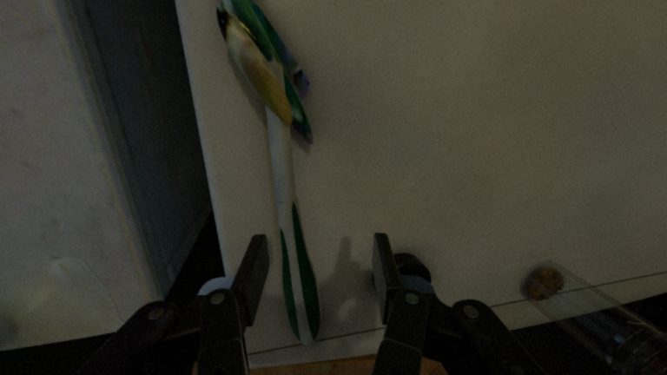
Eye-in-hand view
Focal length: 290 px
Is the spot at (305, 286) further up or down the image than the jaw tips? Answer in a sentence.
In the image, the spot at (305, 286) appears further down.
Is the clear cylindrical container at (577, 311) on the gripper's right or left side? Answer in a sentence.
To grasp the clear cylindrical container, the jaws have to slide right.
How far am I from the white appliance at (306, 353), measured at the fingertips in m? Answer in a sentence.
The separation between the fingertips and the white appliance at (306, 353) measures 0.169 m.
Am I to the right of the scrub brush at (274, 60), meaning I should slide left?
yes
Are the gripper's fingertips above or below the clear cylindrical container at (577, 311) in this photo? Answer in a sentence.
In the photo, the gripper's fingertips are above the clear cylindrical container at (577, 311).
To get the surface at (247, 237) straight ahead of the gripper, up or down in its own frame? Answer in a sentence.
To aim directly at the surface at (247, 237), the end effector must shift, in its own frame, down.
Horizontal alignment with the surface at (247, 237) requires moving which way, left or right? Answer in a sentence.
To reach the surface at (247, 237), the hand has to go left.
